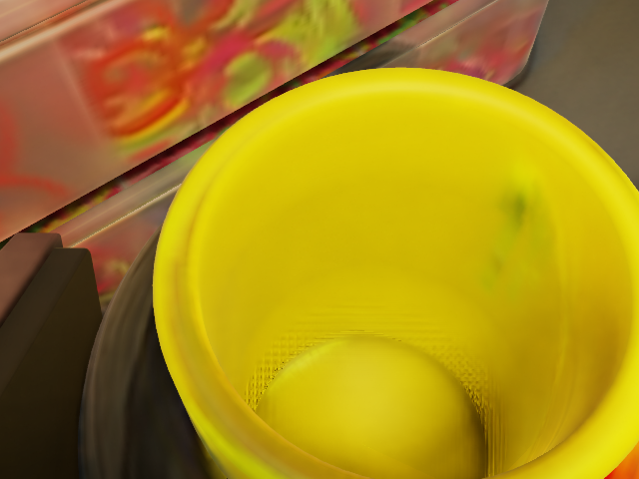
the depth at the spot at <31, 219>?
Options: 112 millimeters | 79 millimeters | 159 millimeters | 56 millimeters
112 millimeters
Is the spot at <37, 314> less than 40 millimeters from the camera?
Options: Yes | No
No
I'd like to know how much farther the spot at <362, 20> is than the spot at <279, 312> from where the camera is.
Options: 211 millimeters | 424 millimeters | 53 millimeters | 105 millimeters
53 millimeters
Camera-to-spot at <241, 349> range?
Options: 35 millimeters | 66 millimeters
66 millimeters
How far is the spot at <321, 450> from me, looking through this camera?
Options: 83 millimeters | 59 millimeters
83 millimeters
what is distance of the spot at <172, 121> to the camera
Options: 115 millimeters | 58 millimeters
115 millimeters
